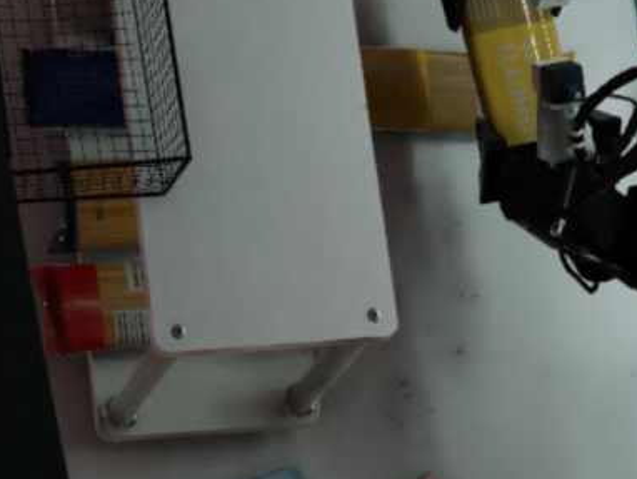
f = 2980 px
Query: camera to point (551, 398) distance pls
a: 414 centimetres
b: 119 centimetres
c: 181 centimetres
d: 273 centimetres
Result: d
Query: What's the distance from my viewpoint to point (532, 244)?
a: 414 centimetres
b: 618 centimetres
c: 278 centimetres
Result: c
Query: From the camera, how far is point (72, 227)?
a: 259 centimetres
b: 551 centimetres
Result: a
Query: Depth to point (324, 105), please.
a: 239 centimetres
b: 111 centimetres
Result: a
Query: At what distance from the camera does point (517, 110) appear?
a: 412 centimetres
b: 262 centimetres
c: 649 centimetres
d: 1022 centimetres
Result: b
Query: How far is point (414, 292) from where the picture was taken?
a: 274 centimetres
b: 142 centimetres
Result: a
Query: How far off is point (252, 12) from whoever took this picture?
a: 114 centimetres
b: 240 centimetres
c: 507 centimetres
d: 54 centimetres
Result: b
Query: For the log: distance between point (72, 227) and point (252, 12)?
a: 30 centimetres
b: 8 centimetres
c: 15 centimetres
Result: a
